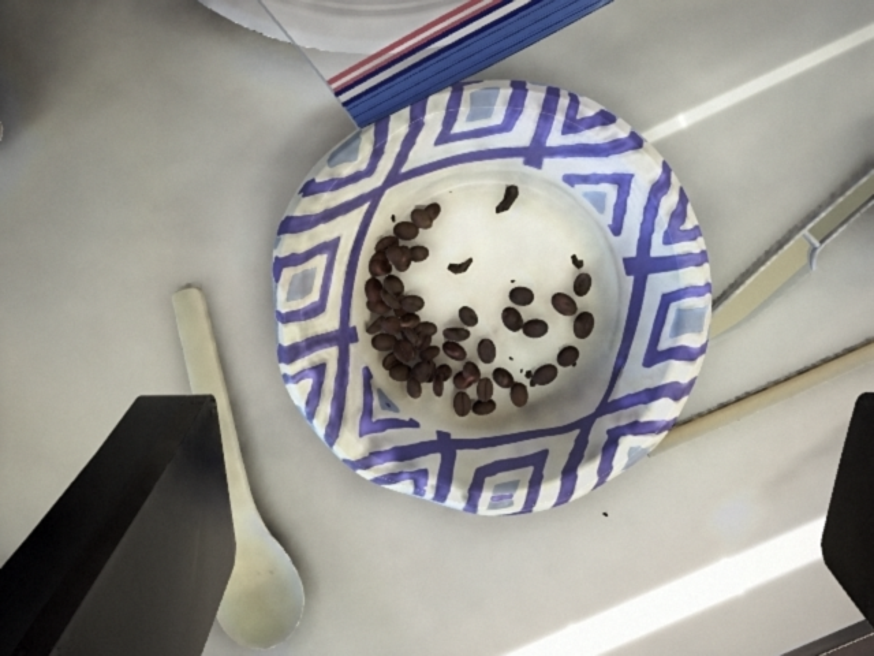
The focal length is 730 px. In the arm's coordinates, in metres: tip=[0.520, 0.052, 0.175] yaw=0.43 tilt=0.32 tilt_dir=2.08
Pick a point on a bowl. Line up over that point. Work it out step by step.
Bowl: at (526, 163)
Where the gripper would land: (476, 316)
Offset right in the image ≈ 0.018 m
Offset up in the image ≈ 0.058 m
Image right, in the arm's axes = (cos(yaw), sin(yaw)) = (cos(0.43), sin(0.43)) = (0.909, 0.417)
Image up, in the arm's axes = (-sin(yaw), cos(yaw)) = (-0.417, 0.909)
Move = offset right × image right + offset up × image up = 0.018 × (0.909, 0.417) + 0.058 × (-0.417, 0.909) = (-0.008, 0.060) m
Goal = tip + move = (0.520, 0.052) + (-0.008, 0.060) = (0.512, 0.112) m
Distance to move = √((-0.008)² + 0.060²) = 0.061 m
Lined up already (within 0.02 m)? 0.061 ≥ 0.02, so no
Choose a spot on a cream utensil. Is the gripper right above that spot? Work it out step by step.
Cream utensil: at (731, 313)
Where the gripper would land: (476, 316)
Offset right in the image ≈ 0.099 m
Offset up in the image ≈ 0.001 m
Image right, in the arm's axes = (cos(yaw), sin(yaw)) = (cos(0.43), sin(0.43)) = (0.909, 0.417)
Image up, in the arm's axes = (-sin(yaw), cos(yaw)) = (-0.417, 0.909)
Move = offset right × image right + offset up × image up = 0.099 × (0.909, 0.417) + 0.001 × (-0.417, 0.909) = (0.090, 0.042) m
Goal = tip + move = (0.520, 0.052) + (0.090, 0.042) = (0.610, 0.094) m
Distance to move = √(0.090² + 0.042²) = 0.099 m
Lined up (within 0.02 m)? 0.099 ≥ 0.02, so no
